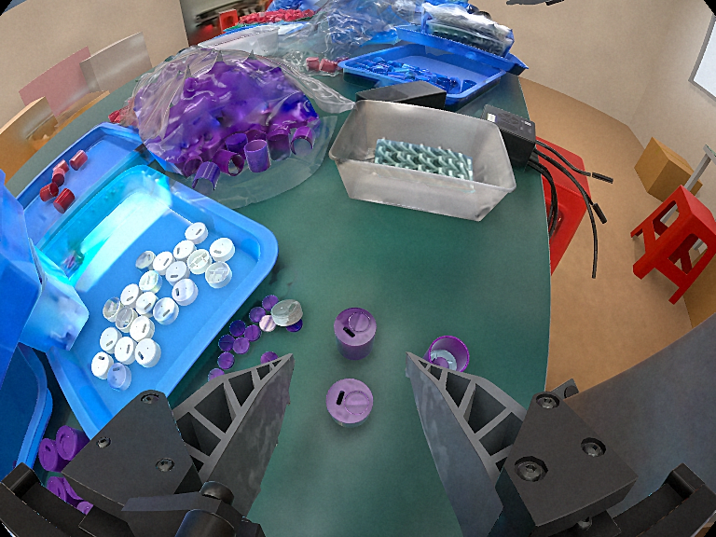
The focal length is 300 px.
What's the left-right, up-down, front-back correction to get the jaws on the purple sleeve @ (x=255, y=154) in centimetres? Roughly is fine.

11 left, 14 up, 22 forward

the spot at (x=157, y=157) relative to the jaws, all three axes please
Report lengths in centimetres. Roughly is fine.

24 left, 15 up, 21 forward

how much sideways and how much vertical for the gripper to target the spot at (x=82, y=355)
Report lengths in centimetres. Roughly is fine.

25 left, 5 down

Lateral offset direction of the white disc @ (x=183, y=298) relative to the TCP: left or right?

left

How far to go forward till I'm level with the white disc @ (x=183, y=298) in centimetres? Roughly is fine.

11

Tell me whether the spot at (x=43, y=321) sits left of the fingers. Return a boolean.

true

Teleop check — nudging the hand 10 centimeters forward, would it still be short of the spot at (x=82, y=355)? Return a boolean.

false

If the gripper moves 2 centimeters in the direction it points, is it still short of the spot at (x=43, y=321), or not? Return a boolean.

true

